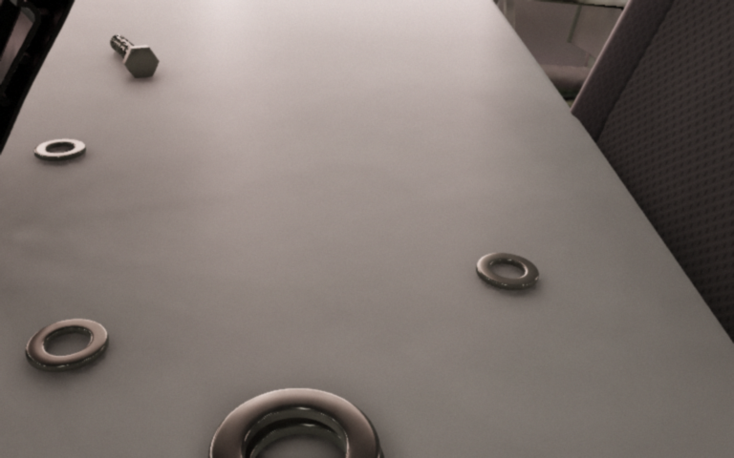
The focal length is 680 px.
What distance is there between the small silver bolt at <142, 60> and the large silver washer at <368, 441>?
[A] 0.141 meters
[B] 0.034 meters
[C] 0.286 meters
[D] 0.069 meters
C
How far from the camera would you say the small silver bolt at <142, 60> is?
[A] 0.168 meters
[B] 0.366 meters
B
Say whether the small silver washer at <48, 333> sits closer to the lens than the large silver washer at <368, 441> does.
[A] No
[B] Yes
A
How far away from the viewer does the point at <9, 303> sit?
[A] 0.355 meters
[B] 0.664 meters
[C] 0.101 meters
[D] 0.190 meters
D
